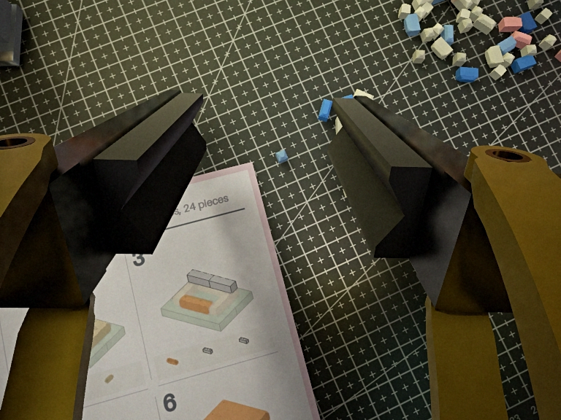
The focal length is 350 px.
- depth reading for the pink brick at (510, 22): 6.2in
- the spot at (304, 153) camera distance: 6.0in
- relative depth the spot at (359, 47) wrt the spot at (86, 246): 3.9in
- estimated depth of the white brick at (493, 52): 6.1in
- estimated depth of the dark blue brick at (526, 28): 6.2in
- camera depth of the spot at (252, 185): 5.8in
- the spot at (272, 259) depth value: 5.6in
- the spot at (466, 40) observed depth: 6.3in
